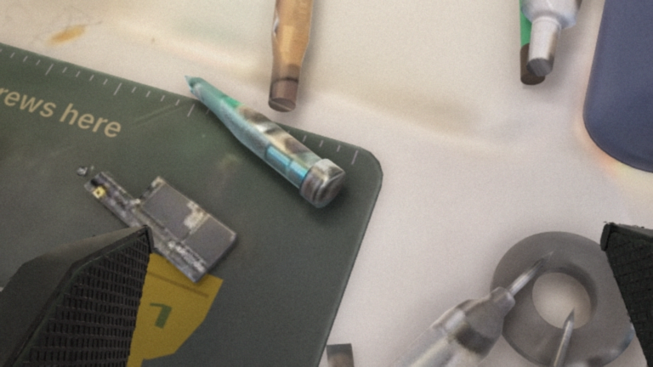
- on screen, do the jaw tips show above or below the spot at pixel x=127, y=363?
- above
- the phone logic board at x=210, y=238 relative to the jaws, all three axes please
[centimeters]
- 5.4 cm left, 6.6 cm down, 9.7 cm forward
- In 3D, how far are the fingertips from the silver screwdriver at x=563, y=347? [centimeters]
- 11.8 cm
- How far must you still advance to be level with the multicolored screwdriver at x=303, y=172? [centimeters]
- 10.4 cm
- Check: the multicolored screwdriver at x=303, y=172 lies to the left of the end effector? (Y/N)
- Y
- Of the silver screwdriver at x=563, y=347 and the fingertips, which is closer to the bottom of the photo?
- the silver screwdriver at x=563, y=347
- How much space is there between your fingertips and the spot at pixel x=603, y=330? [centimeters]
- 12.9 cm
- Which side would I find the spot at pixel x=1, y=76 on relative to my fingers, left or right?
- left
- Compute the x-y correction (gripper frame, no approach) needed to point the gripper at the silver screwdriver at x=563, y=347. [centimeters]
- 7.1 cm right, 7.9 cm down
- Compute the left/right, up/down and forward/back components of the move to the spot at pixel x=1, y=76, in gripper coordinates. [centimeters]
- 16.4 cm left, 2.4 cm down, 17.4 cm forward
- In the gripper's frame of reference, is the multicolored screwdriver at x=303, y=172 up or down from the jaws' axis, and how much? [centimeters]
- 4.0 cm down
